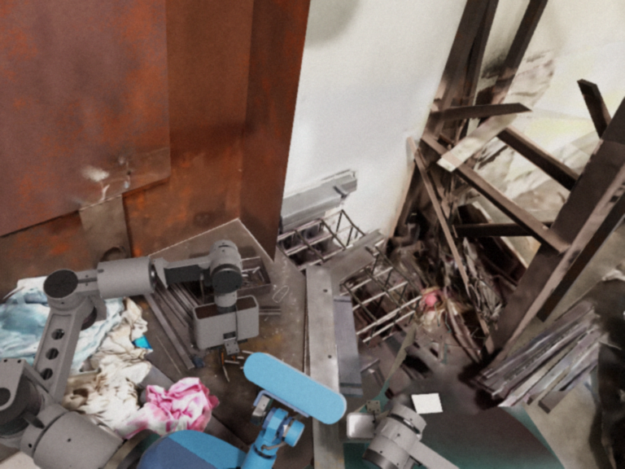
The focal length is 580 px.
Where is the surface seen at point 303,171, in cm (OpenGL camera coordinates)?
(-3.2, 21.3, -194.4)

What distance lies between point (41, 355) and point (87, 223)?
354 mm

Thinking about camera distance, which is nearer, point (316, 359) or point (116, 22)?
point (116, 22)

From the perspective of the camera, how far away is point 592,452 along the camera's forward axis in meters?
2.186

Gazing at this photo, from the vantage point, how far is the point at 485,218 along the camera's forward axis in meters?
2.556

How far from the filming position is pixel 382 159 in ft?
7.262

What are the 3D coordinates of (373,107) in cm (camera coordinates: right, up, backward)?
(20.9, 43.3, -195.4)

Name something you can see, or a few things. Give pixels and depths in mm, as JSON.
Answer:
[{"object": "long grey steel plate", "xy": [319, 330], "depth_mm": 1467}, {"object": "grey steel mesh cages", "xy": [384, 292], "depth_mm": 1769}]

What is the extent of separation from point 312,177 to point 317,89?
36.6 centimetres

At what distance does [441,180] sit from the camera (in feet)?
7.985

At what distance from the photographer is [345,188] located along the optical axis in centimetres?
196.7

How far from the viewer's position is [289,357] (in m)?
1.416

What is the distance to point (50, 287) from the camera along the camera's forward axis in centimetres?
106.6

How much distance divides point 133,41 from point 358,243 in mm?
1013

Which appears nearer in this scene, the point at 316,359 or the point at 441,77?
the point at 316,359

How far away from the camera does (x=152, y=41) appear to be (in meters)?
1.074

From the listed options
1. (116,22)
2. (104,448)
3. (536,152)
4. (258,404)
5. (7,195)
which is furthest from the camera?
(536,152)

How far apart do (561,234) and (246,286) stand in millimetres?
1041
